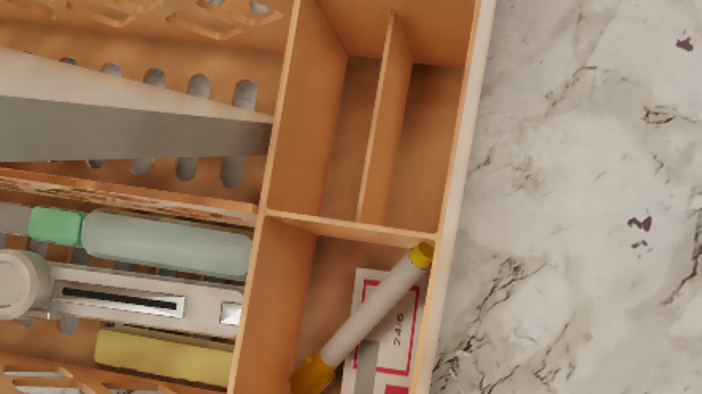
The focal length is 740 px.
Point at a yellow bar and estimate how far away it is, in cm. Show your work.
Position in the image: (156, 359)
Endpoints: (160, 374), (167, 333)
Span in pixels = √((167 − 160)² + (374 − 333)²) = 42 px
Real span ≈ 1.8 cm
Distance from the camera = focal length × real span / span in pixels = 740 × 1.8 / 42 = 31.7 cm
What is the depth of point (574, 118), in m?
0.322
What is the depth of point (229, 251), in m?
0.312
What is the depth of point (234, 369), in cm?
24.6
